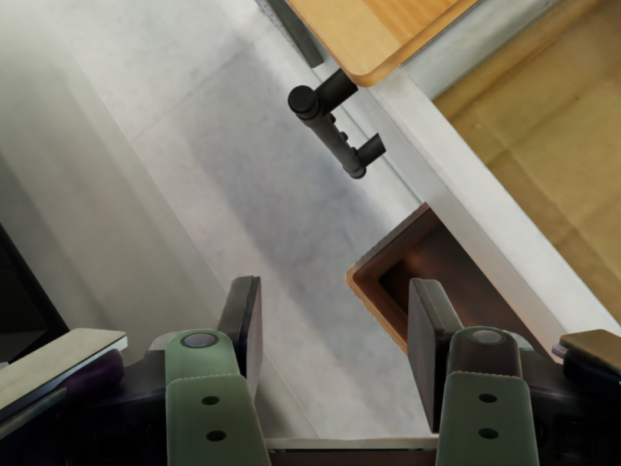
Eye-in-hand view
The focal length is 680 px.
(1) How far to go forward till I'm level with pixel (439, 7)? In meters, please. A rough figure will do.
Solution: Looks like 0.04 meters.
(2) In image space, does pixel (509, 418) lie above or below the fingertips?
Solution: Pixel (509, 418) appears below the fingertips in the picture.
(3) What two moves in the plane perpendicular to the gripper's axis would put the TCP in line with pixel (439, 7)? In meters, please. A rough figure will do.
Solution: It's 0.03 meters right and 0.08 meters up.
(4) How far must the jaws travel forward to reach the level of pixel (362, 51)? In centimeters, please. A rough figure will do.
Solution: That'd be 4 centimeters.
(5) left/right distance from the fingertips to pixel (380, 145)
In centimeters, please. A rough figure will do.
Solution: 4 centimeters right, roughly.
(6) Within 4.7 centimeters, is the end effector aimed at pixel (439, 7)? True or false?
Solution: false
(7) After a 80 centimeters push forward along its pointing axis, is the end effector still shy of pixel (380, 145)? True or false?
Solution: false
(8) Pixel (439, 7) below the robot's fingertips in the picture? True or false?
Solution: False.
